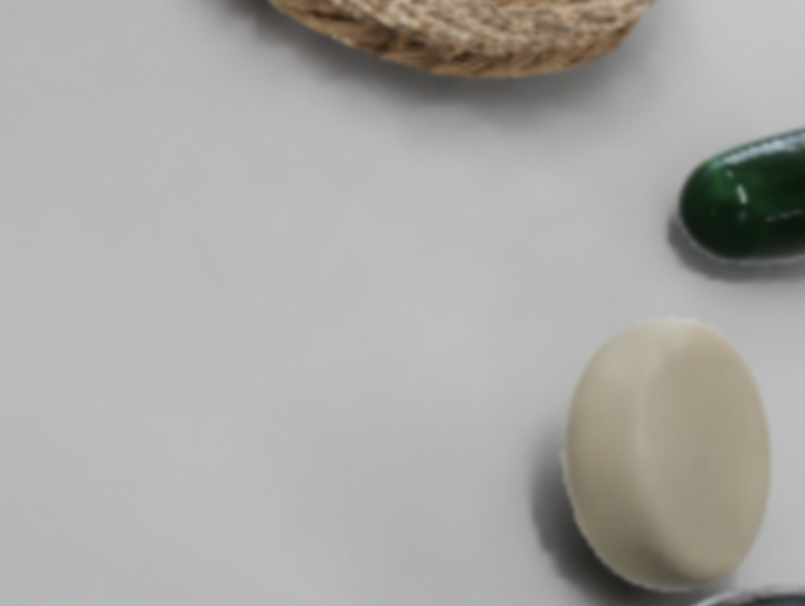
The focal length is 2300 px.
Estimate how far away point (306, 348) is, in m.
0.669
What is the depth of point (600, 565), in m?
0.675
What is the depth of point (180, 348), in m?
0.643
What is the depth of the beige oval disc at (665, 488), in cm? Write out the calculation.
True span ≈ 7.7 cm
Edges: (665, 318), (665, 591)
Span in the image = 591 − 318 = 273 px
Depth = focal length × true span / span in the image = 2300 × 7.7 / 273 = 64.9 cm
